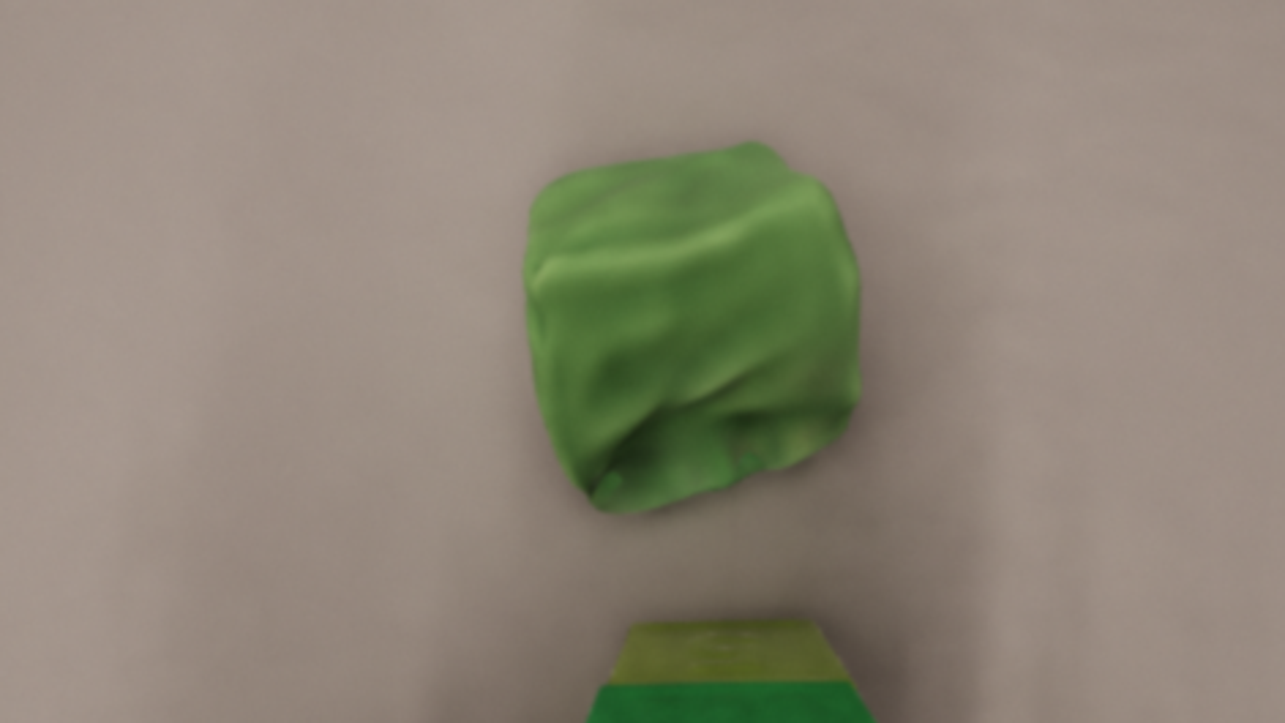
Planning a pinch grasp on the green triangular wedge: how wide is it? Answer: 0.081 m.
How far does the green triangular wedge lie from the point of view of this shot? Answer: 0.160 m.
